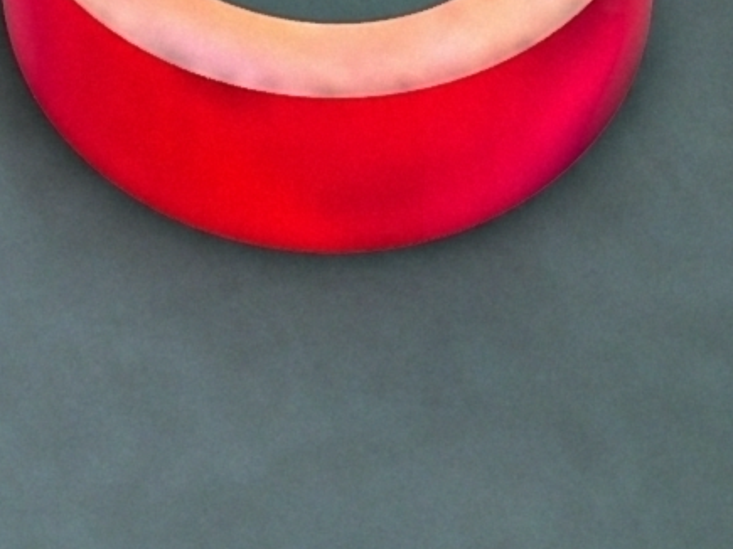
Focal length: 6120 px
### Distance between the red tape roll near (272, 130) and the surface at (292, 455) please
Don't use digits.
Five centimetres

### Would you say the red tape roll near (272, 130) lies more than 50 centimetres from where the camera is?
Yes

### Determine the distance from the surface at (16, 519) to the surface at (575, 465). Don't use digits.
Eight centimetres

### What distance is the surface at (292, 455) from the camera at? Don't use digits.
Ninety-one centimetres

### What's the depth to the surface at (639, 305)? Don't use digits.
Ninety-three centimetres

